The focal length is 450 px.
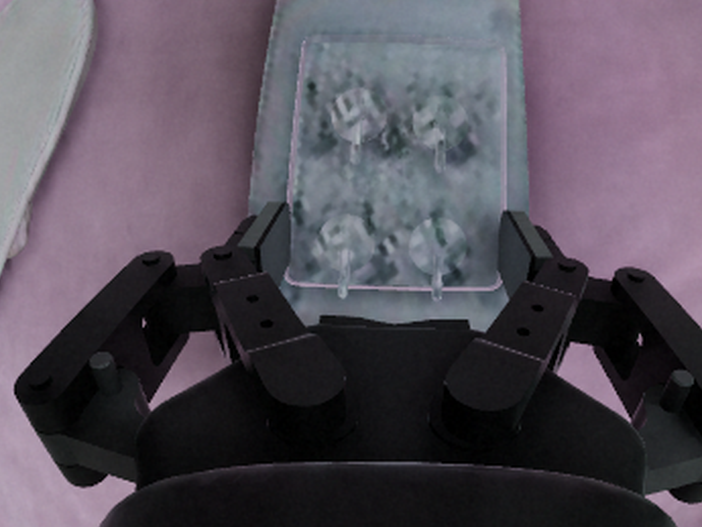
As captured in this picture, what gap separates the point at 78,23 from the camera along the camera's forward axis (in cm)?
17.6

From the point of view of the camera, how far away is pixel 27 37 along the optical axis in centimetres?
18.0

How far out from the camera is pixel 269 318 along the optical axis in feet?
0.271

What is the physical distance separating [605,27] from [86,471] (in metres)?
0.243

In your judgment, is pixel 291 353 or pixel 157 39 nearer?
pixel 291 353

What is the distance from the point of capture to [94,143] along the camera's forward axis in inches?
7.38

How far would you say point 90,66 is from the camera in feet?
0.618

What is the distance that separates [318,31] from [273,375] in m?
0.139

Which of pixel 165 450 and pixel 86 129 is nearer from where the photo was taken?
pixel 165 450

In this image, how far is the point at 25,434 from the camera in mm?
194

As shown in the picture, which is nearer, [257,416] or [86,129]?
[257,416]

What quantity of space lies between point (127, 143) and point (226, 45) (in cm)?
6.4

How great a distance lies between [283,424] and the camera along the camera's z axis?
0.064 m

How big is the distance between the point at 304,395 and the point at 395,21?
146 mm

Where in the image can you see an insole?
(39,29)

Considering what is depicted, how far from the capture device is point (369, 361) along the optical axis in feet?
0.266

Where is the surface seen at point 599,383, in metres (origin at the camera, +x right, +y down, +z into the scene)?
(0.102, 0.055, 0.168)

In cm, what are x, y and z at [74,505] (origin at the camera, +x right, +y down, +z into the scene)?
(-14.9, 13.5, 19.2)
